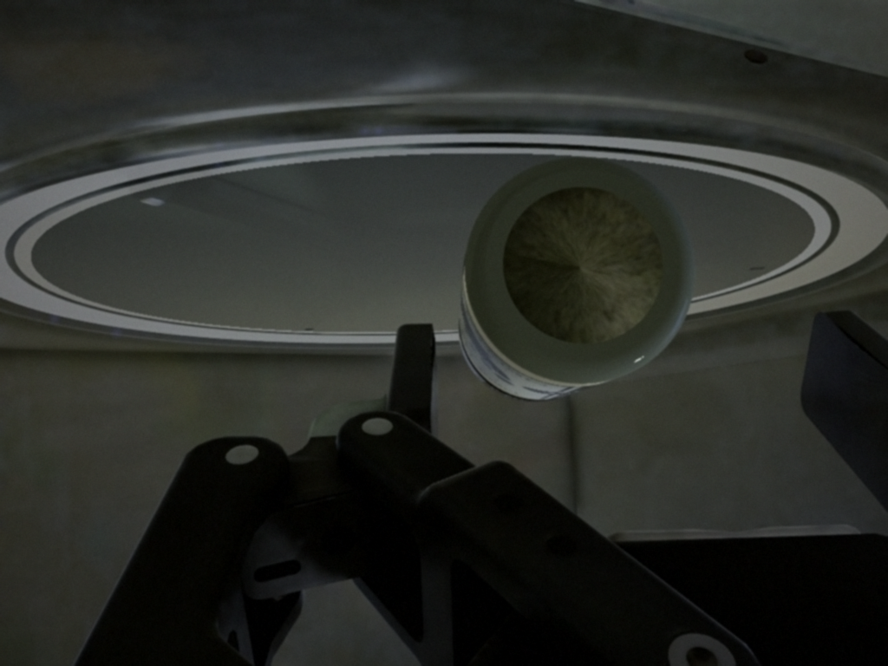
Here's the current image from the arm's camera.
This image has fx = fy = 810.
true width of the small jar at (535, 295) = 0.05 m.
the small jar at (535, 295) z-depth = 0.15 m.
